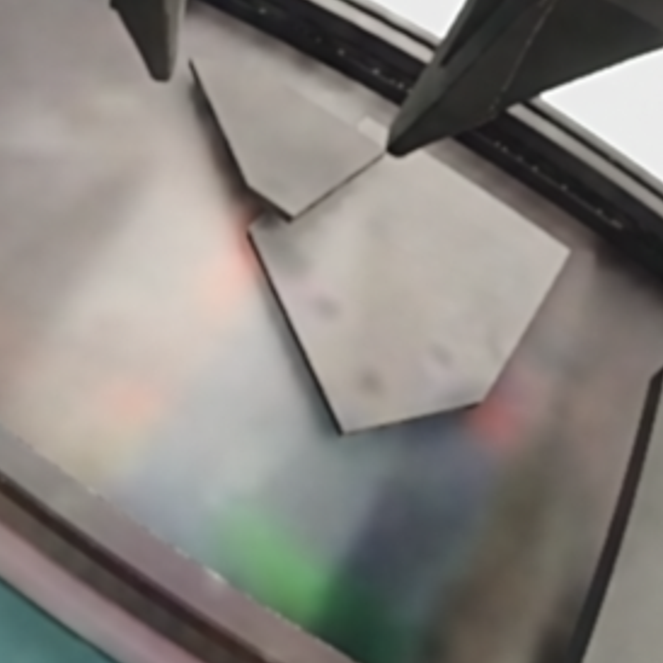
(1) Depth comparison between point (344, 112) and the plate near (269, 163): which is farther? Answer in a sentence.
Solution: Point (344, 112) is deeper.
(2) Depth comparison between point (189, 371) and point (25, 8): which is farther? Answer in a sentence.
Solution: Point (25, 8) is deeper.
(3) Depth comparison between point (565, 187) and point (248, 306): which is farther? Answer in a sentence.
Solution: Point (565, 187) is deeper.
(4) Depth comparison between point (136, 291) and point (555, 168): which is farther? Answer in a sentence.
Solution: Point (555, 168) is deeper.
